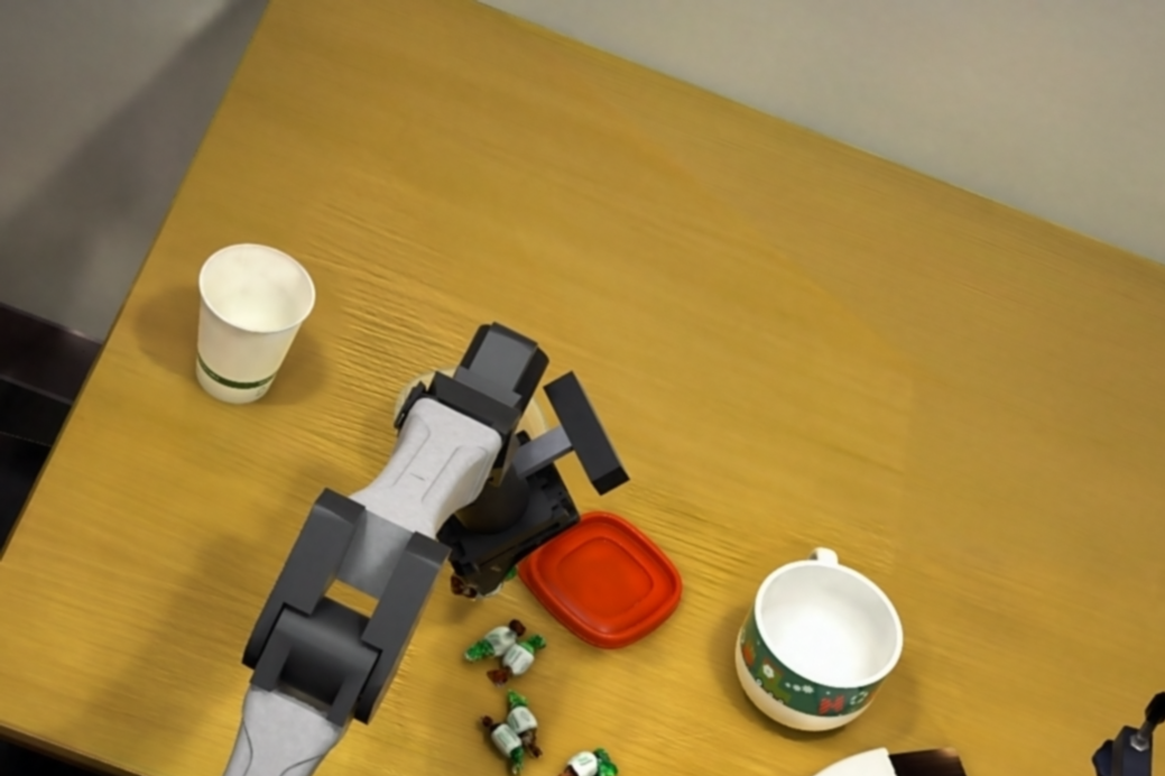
how wide the white paper cup at pixel (243, 289) is in meters?
The span of the white paper cup at pixel (243, 289) from edge to edge is 0.08 m.
Work out how long the white paper cup at pixel (243, 289) is. Give it in meters.
End to end, the white paper cup at pixel (243, 289) spans about 0.13 m.
Please tell me the depth of the red plastic lid at pixel (613, 611) as seen from the camera. Give it in meters.
The scene depth at the red plastic lid at pixel (613, 611) is 2.72 m.
